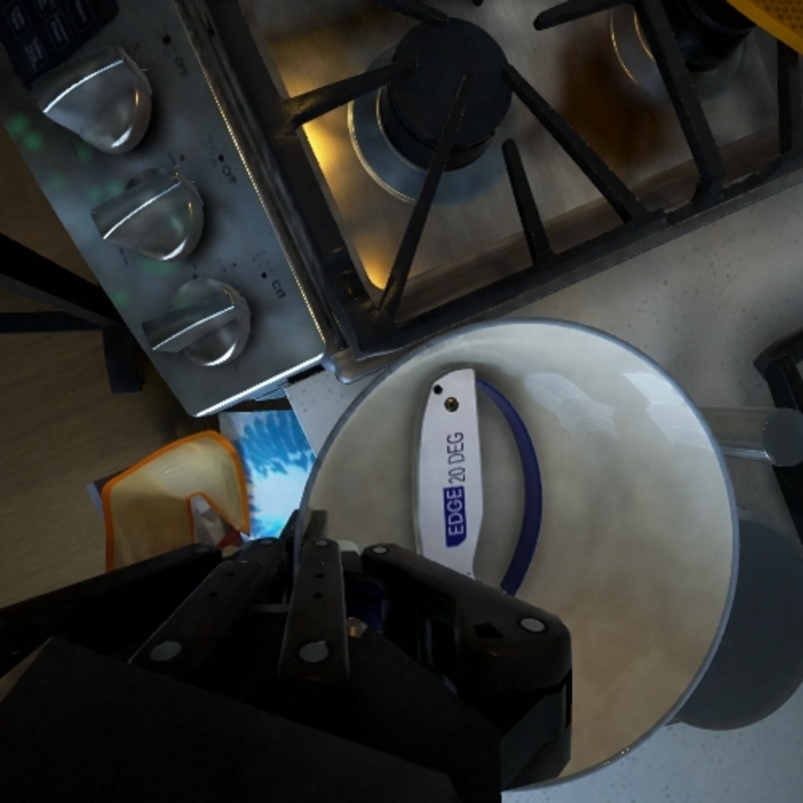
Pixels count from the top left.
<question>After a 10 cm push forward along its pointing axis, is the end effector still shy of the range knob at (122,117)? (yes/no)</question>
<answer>no</answer>
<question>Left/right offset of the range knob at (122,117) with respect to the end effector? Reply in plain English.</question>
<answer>Looks like 11.2 cm to the left.</answer>
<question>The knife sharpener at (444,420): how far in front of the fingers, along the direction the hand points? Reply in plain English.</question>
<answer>2.4 cm along the approach axis.</answer>
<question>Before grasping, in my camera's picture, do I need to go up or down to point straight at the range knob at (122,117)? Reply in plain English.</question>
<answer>Direction: up.</answer>
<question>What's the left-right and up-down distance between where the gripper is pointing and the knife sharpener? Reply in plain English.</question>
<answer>The offset is 6.3 cm to the right and 4.7 cm up.</answer>
